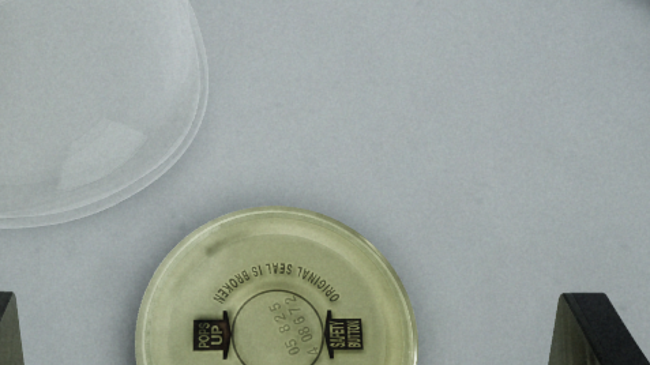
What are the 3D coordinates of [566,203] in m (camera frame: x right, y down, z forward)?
(0.063, 0.005, 0.242)

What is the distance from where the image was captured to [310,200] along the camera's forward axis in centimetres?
23.6

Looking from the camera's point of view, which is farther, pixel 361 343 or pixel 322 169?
pixel 322 169

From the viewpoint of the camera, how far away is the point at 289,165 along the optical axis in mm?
239

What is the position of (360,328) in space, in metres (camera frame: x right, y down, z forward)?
(0.008, 0.034, 0.213)

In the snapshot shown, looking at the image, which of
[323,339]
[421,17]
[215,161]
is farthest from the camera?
[421,17]

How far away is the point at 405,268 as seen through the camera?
230 millimetres

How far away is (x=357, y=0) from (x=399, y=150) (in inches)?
1.94

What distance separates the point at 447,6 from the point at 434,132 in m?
0.042

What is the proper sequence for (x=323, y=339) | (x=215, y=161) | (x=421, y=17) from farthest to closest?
1. (x=421, y=17)
2. (x=215, y=161)
3. (x=323, y=339)

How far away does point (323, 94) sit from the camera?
0.818ft

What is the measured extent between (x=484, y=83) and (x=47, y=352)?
137 mm

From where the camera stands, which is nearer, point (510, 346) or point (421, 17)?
point (510, 346)

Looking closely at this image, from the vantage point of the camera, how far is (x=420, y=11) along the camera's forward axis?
263 mm

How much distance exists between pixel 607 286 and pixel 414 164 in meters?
0.057

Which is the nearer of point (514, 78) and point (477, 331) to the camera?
point (477, 331)

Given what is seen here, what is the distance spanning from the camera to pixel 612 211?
24.2cm

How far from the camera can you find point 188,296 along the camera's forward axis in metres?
0.212

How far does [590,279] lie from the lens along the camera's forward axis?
23.4 centimetres

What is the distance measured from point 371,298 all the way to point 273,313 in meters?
0.024

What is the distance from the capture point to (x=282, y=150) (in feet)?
0.791

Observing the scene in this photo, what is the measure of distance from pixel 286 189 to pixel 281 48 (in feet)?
0.143

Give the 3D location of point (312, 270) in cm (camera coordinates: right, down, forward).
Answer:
(-0.3, 2.1, 21.8)
